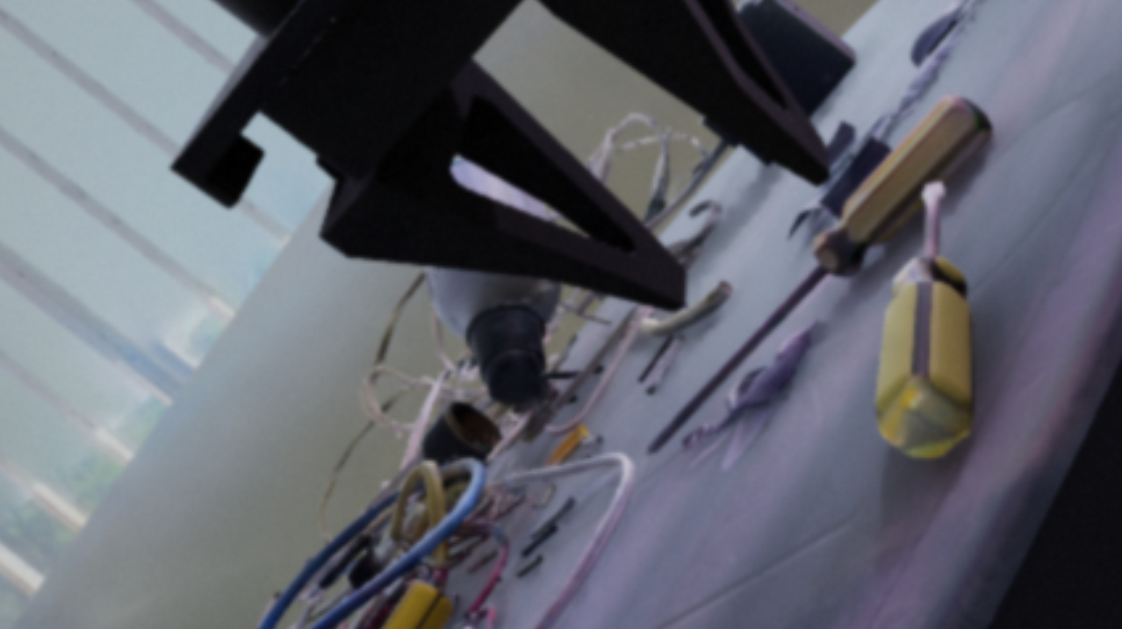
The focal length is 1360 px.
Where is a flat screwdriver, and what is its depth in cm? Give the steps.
Pixel: (933, 288)
Edges: (885, 319), (971, 319)
Size in pixels = 971 − 885 = 86 px
Actual size ≈ 1.8 cm
Depth = focal length × actual size ÷ size in pixels = 1360 × 1.8 ÷ 86 = 28.5 cm
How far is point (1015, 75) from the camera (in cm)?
42.2
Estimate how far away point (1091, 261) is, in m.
0.265
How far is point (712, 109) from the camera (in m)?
0.248
